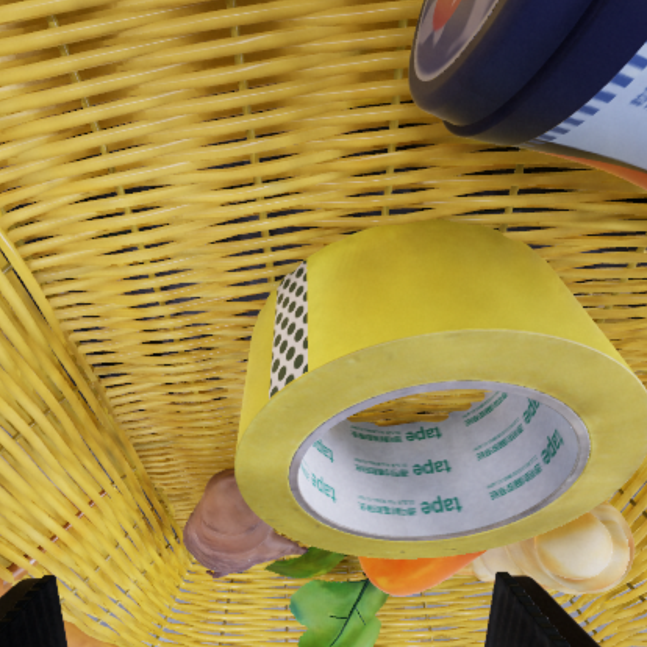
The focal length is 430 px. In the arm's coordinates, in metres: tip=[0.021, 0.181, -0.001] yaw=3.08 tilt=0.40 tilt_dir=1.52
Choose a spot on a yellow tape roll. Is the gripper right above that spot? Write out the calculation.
Yellow tape roll: at (549, 380)
Going straight down, the gripper lands at: (283, 445)
Offset right in the picture ≈ 0.058 m
Offset up in the picture ≈ 0.024 m
Picture right, in the arm's axes = (cos(yaw), sin(yaw)) = (cos(3.08), sin(3.08)) = (-0.998, 0.062)
Picture up, in the arm's axes = (-sin(yaw), cos(yaw)) = (-0.062, -0.998)
Move = offset right × picture right + offset up × picture up = 0.058 × (-0.998, 0.062) + 0.024 × (-0.062, -0.998) = (-0.059, -0.020) m
Goal = tip + move = (0.021, 0.181) + (-0.059, -0.020) = (-0.038, 0.161) m
Distance to move = √((-0.059)² + (-0.020)²) = 0.062 m
Lined up (within 0.02 m)? 0.062 ≥ 0.02, so no
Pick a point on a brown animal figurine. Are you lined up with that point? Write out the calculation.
Brown animal figurine: at (230, 543)
Going straight down, the gripper lands at: (283, 445)
Offset right in the picture ≈ -0.028 m
Offset up in the picture ≈ -0.100 m
Picture right, in the arm's axes = (cos(yaw), sin(yaw)) = (cos(3.08), sin(3.08)) = (-0.998, 0.062)
Picture up, in the arm's axes = (-sin(yaw), cos(yaw)) = (-0.062, -0.998)
Move = offset right × picture right + offset up × picture up = -0.028 × (-0.998, 0.062) + (-0.100) × (-0.062, -0.998) = (0.034, 0.098) m
Goal = tip + move = (0.021, 0.181) + (0.034, 0.098) = (0.055, 0.279) m
Distance to move = √(0.034² + 0.098²) = 0.104 m
Lined up (within 0.02 m)? 0.104 ≥ 0.02, so no
